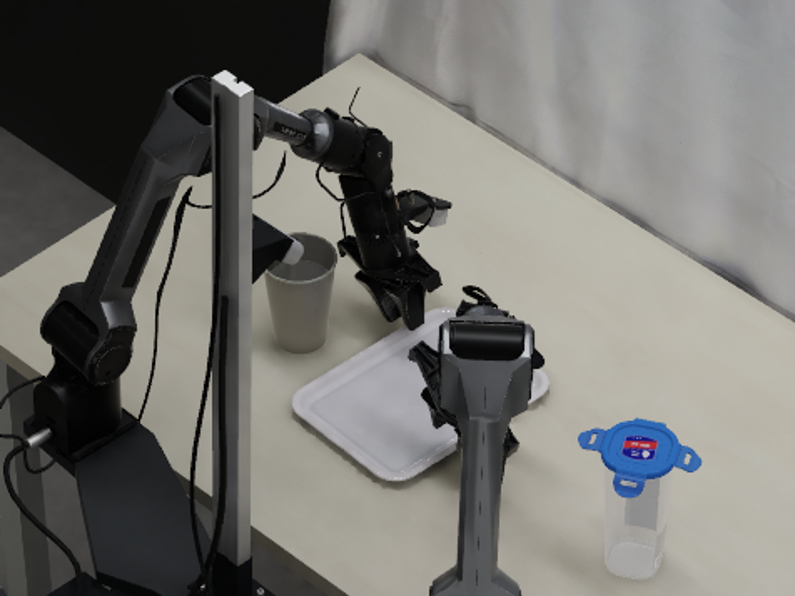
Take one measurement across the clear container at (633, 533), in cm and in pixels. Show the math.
Actual size ≈ 6.7 cm
Edges: (604, 521), (666, 524)
Size in pixels = √((666 - 604)² + (524 - 521)²) = 62 px
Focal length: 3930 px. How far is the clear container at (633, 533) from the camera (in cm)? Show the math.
Distance from the camera = focal length × actual size / size in pixels = 3930 × 6.7 / 62 = 424.7 cm
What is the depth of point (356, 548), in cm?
433.2
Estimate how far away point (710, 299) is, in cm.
464.8
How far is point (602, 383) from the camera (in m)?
4.54
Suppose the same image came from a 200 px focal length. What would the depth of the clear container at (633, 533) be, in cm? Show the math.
Distance from the camera = focal length × actual size / size in pixels = 200 × 6.7 / 62 = 21.6 cm
